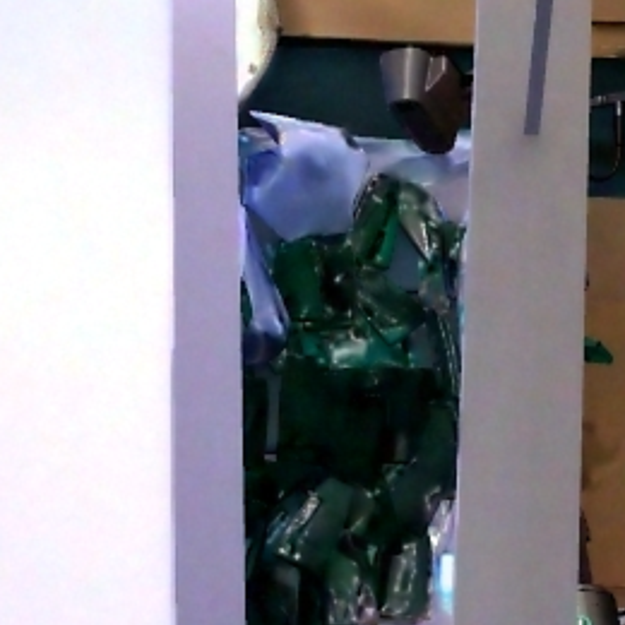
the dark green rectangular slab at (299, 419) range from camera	3.7 meters
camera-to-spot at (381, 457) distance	3.7 meters
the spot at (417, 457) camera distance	3.7 meters
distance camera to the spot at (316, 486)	3.7 meters
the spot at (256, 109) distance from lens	4.0 meters
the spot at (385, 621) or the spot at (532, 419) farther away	The spot at (385, 621)
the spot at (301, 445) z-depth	3.7 meters
